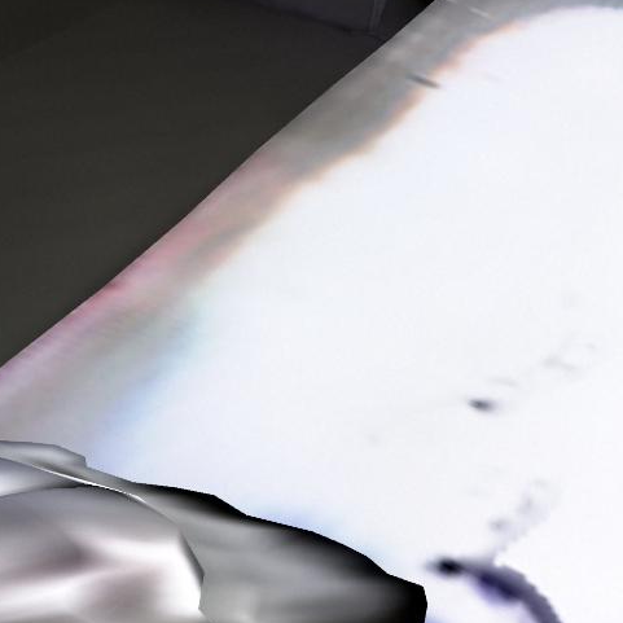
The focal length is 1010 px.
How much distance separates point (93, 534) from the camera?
42.1cm

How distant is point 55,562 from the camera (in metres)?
0.412

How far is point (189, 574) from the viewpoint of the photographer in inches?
16.92

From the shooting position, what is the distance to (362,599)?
476mm

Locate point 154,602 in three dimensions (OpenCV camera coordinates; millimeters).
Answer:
(-64, 119, 418)

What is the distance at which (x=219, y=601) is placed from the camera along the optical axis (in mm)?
461

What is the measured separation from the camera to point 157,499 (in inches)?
20.18

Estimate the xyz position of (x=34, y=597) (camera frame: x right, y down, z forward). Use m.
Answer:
(-0.108, 0.113, 0.405)

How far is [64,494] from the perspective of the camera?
435 mm

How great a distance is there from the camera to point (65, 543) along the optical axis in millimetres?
415

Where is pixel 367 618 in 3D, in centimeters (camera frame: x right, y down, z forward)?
(2.6, 14.3, 46.9)

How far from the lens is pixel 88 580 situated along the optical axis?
1.340 ft
